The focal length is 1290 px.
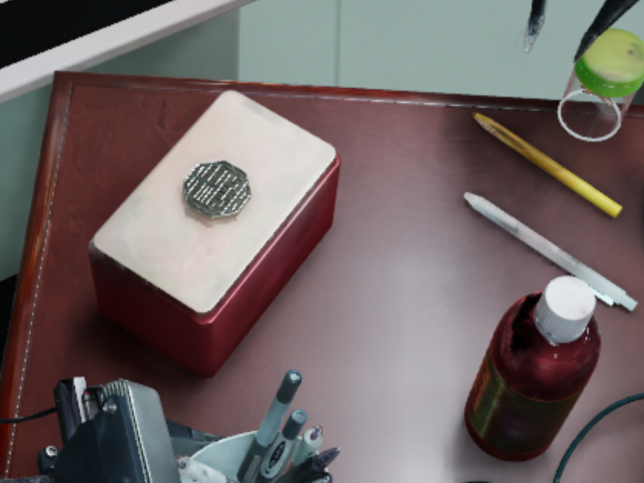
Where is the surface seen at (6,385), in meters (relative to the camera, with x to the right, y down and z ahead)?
(-0.205, 0.094, 0.834)

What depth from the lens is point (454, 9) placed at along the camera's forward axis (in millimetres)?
1939

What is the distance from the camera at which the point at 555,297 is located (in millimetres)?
698

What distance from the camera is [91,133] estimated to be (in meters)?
0.939

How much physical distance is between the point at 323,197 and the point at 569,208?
7.67 inches

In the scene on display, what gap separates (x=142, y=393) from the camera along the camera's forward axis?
0.657 m

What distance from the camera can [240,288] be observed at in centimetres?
79.2

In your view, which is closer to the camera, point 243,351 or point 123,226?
point 123,226

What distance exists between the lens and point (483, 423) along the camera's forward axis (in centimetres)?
80.3

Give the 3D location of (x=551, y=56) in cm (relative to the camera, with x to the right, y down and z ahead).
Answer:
(33.6, -27.2, 190.4)

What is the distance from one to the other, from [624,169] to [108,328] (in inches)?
15.45

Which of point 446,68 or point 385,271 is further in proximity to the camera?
point 446,68

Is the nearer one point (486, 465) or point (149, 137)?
point (486, 465)

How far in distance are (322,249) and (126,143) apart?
16.6cm

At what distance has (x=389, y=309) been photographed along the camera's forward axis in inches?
34.65

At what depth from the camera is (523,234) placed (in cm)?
90.8

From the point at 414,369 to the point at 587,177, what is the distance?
20.7cm
